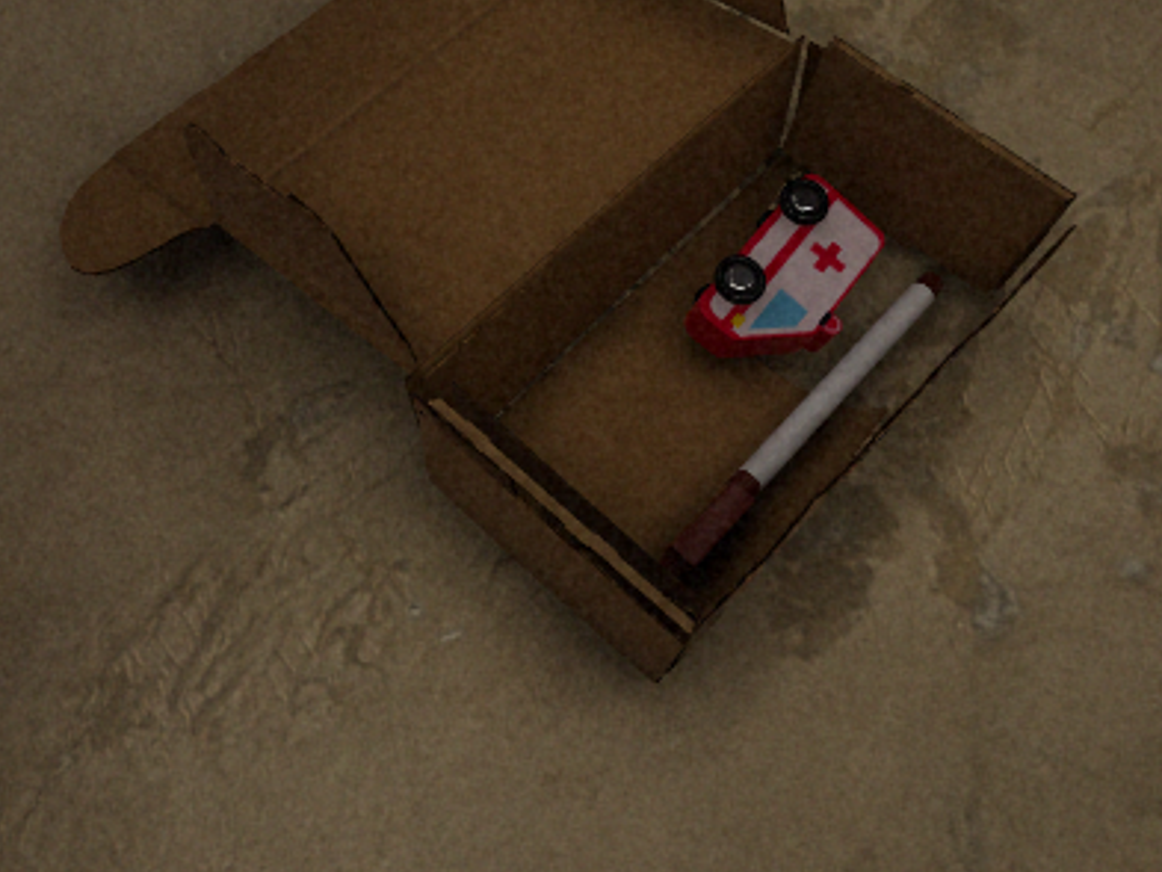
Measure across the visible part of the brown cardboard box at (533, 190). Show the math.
Real size ~ 23.8 cm
Edges: (328, 2), (845, 476)
Apparent size = sqrt((845 - 328)**2 + (476 - 2)**2) = 701 px
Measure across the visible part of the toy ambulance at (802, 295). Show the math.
Real size ~ 4.1 cm
Edges: (742, 245), (842, 329)
Apparent size = sqrt((842 - 742)**2 + (329 - 245)**2) = 131 px
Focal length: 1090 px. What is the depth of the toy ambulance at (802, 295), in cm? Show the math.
Distance = focal length * real size / apparent size = 1090 * 4.1 / 131 = 34.1 cm
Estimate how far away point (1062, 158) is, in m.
0.401
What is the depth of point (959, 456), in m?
0.345
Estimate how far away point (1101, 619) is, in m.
0.324
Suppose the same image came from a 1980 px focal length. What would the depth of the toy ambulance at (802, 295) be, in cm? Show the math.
Distance = focal length * real size / apparent size = 1980 * 4.1 / 131 = 62.0 cm
